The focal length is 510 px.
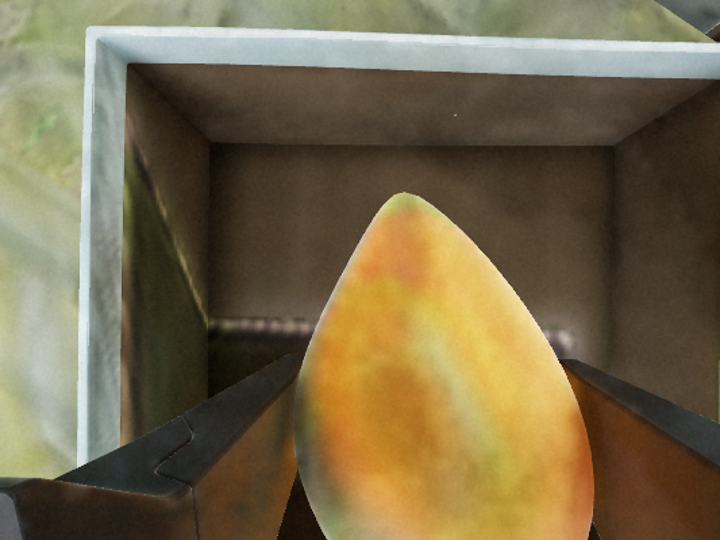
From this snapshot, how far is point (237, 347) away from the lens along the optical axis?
0.18 meters

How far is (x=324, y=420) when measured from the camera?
79 millimetres

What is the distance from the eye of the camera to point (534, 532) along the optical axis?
0.07 metres

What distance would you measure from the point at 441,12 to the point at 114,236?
0.13 meters

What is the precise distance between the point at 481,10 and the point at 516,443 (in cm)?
16.0

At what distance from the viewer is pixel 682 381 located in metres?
0.13

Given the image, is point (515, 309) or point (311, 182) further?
point (311, 182)

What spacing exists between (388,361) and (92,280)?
2.76 inches

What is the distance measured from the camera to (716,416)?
117 millimetres

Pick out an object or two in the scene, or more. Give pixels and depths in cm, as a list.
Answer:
- mango (408,440): 7.3 cm

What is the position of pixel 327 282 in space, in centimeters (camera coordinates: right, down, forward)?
(-1.1, 0.4, 17.9)

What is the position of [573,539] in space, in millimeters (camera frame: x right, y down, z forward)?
(31, 39, 74)

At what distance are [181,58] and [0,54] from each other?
0.11 m

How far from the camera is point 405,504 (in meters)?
0.07

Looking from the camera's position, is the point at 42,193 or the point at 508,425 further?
the point at 42,193

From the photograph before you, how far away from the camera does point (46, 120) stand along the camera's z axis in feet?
0.61

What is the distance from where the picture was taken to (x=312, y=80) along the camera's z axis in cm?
12.8
